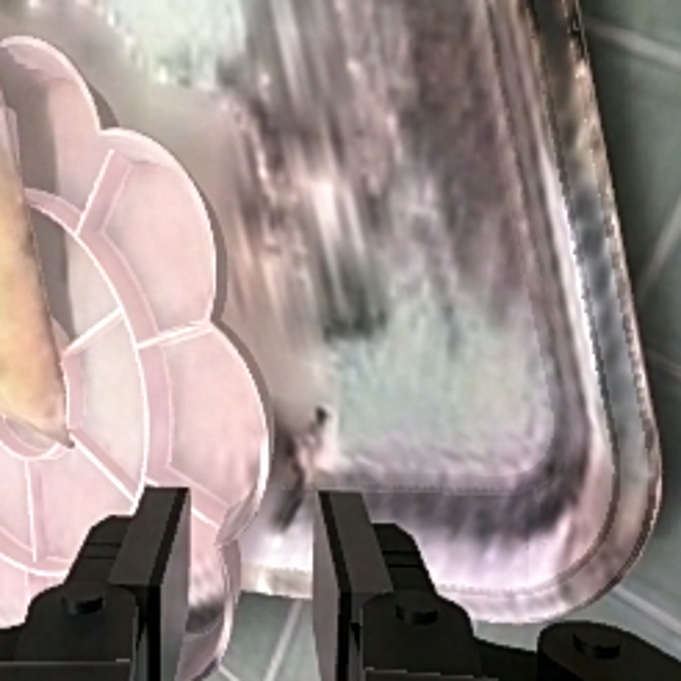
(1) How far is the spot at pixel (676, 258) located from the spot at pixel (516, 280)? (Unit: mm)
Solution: 28 millimeters
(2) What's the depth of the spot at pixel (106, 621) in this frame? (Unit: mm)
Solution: 109 millimeters
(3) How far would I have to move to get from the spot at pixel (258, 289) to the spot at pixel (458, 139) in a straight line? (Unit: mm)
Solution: 60 millimeters
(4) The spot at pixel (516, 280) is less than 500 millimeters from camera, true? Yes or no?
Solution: Yes
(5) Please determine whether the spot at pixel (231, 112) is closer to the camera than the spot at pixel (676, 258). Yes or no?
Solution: No
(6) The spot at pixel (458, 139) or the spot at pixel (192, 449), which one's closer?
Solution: The spot at pixel (458, 139)
